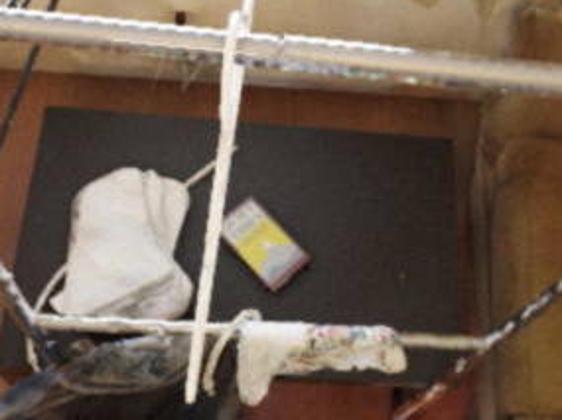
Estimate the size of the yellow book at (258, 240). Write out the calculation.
Physical span ≈ 18.7 cm
Edge pixels: (230, 211), (291, 276)
Apparent span = √((291 − 230)² + (276 − 211)²) = 89 px
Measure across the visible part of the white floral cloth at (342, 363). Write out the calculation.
Physical span ≈ 26.5 cm
Edge pixels: (239, 363), (405, 363)
Apparent span = 405 − 239 = 166 px
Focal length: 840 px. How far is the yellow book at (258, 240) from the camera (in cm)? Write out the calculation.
Depth = focal length × physical span / apparent span = 840 × 18.7 / 89 = 176.5 cm
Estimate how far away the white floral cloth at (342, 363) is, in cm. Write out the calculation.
Depth = focal length × physical span / apparent span = 840 × 26.5 / 166 = 134.1 cm
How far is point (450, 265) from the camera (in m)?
1.793
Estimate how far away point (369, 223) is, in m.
1.804
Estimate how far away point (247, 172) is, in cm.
181.0
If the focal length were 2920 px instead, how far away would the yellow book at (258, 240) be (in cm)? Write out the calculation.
Depth = focal length × physical span / apparent span = 2920 × 18.7 / 89 = 613.5 cm
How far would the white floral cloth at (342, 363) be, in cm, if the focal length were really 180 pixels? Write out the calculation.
Depth = focal length × physical span / apparent span = 180 × 26.5 / 166 = 28.7 cm
